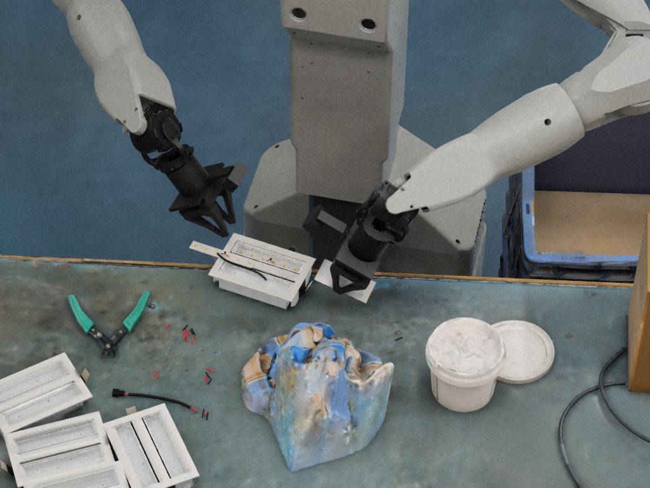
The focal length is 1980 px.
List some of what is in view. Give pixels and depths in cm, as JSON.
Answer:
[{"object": "white tub", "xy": [466, 370], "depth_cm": 310.5}, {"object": "dark cable", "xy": [574, 476], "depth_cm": 306.7}, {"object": "white led housing", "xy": [280, 281], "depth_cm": 330.1}, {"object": "blue checked cloth", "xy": [292, 386], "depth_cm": 306.4}]

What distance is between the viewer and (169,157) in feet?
10.700

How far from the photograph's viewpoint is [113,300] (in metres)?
3.313

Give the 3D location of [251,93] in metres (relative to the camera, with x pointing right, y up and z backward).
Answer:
(-0.180, 0.366, -4.820)

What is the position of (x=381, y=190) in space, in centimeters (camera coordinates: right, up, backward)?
(8.8, 8.3, -305.0)

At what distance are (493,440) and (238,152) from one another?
171.4 cm

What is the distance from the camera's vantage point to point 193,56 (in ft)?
16.107

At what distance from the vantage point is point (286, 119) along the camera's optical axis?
4.761m

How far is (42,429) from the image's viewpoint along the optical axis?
3081 mm

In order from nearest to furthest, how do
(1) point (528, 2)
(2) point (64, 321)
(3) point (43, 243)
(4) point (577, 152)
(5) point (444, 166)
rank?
(5) point (444, 166) → (2) point (64, 321) → (4) point (577, 152) → (3) point (43, 243) → (1) point (528, 2)

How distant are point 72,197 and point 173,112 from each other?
139.7cm

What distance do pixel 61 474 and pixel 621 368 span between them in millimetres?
921

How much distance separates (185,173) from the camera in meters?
3.236

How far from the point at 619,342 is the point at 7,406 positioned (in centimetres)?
100.2

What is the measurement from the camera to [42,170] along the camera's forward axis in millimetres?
4637

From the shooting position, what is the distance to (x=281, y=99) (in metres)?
4.807

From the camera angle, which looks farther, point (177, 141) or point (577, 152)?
point (577, 152)

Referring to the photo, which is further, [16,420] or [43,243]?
[43,243]
